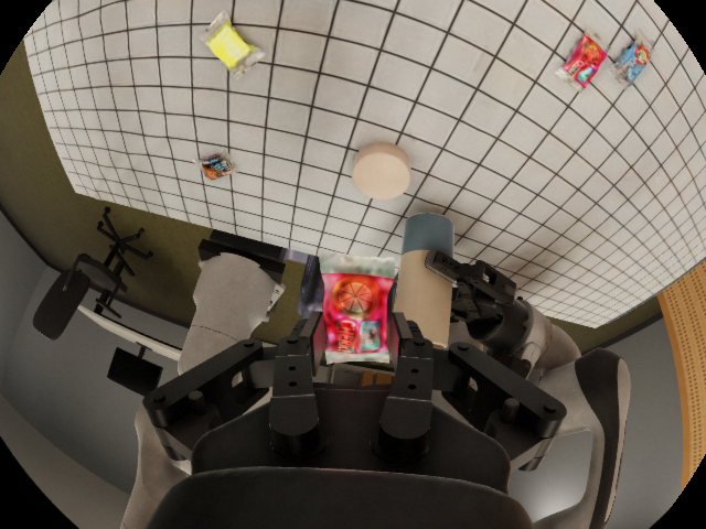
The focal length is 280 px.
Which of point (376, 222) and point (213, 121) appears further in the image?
point (376, 222)

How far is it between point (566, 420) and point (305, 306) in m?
0.538

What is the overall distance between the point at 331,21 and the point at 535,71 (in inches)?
7.37

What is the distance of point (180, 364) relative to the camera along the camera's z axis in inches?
14.41

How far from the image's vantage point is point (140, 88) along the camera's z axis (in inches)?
8.49

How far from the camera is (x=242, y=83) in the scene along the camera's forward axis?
0.223 m

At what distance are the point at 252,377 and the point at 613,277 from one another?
0.632m

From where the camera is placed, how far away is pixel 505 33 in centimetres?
15.0

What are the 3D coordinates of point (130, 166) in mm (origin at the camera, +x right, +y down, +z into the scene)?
(-357, -157, 323)

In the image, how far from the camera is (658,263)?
0.316 m

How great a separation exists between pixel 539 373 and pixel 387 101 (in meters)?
0.376

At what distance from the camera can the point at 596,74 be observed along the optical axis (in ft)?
0.472

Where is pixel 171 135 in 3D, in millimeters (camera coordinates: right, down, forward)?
(-235, -168, 276)

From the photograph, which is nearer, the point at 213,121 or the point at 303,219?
the point at 213,121

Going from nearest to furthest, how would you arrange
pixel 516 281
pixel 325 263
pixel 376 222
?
pixel 325 263, pixel 376 222, pixel 516 281

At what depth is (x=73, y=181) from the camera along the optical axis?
1.148 ft

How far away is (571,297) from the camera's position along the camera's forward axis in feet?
1.502
